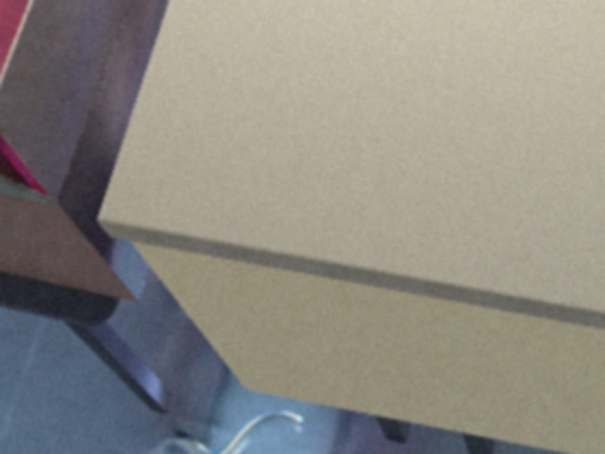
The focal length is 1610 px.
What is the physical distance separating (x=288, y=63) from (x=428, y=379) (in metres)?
0.339

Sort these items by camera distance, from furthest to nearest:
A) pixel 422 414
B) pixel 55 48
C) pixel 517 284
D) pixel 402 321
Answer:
pixel 422 414 > pixel 55 48 > pixel 402 321 > pixel 517 284

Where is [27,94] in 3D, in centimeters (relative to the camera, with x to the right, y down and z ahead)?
(-22.2, -10.8, 134.7)

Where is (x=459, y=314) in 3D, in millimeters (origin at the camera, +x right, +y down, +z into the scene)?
(114, 64, 1173)

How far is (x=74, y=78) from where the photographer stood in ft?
4.702

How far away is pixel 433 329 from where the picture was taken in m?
1.228

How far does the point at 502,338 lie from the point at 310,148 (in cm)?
20.8

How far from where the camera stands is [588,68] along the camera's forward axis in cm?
113.1

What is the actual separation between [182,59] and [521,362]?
0.349 m

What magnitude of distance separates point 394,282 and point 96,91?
1.556 feet

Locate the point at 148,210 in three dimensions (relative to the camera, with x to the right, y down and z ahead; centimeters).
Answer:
(-10.8, -1.1, 115.4)

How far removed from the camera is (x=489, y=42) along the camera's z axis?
3.784 ft

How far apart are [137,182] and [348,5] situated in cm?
20.1

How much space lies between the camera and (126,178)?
3.827 feet

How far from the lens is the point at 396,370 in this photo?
1.374 metres

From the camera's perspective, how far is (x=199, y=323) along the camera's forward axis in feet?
4.553

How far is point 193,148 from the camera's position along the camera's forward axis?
1.166 m

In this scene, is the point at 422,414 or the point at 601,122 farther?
the point at 422,414

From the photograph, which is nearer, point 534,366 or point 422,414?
point 534,366

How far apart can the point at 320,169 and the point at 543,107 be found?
0.535 feet

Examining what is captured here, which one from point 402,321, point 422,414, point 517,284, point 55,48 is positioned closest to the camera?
point 517,284

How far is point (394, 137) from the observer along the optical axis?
1.140 metres
